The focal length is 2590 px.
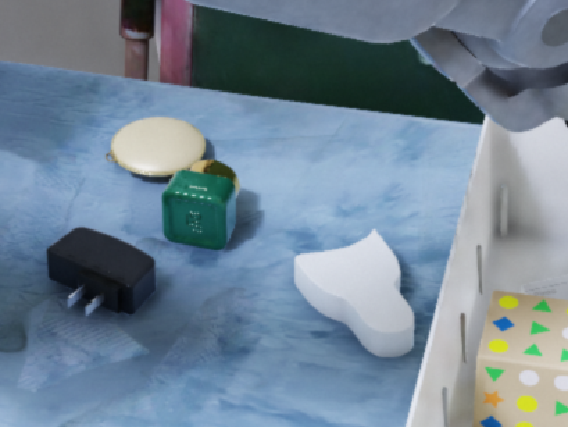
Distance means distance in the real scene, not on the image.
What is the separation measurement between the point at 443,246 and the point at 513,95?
0.865ft

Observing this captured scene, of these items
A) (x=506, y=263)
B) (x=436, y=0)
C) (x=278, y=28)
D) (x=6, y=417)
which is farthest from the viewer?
(x=278, y=28)

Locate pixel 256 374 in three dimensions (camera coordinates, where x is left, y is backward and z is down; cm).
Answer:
(1.5, -141.9, 8.8)

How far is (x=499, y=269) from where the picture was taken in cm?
148.8

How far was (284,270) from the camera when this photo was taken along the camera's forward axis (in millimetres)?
1490

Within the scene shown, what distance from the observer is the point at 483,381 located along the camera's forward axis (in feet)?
4.442

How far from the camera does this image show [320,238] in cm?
151.3

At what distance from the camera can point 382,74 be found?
1.778m

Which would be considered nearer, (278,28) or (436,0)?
(436,0)

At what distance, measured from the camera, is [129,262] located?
1459 mm

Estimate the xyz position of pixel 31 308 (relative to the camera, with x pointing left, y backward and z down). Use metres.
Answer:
(0.143, -1.463, 0.053)

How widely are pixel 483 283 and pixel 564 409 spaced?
5.48 inches

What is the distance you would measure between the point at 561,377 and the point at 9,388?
301mm

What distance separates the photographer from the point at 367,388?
141.1cm

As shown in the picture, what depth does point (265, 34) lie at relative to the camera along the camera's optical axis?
179.0 centimetres

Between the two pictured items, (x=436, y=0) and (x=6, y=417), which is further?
(x=6, y=417)

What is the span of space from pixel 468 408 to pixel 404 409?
3.4 centimetres
